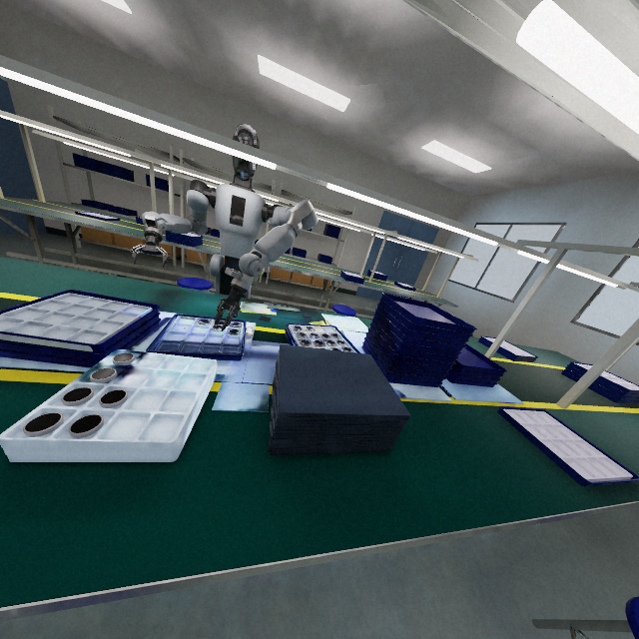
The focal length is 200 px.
### Distance of the pale blue sheet located at (x=233, y=366) from the lens?
699 millimeters

### Estimate the real-world distance between the white compartment tray located at (x=88, y=415) and the dark blue tray located at (x=430, y=335).
963 millimeters

### Tell me how far into the scene the white compartment tray located at (x=88, y=415) sits, measured from the camera.
391 millimeters

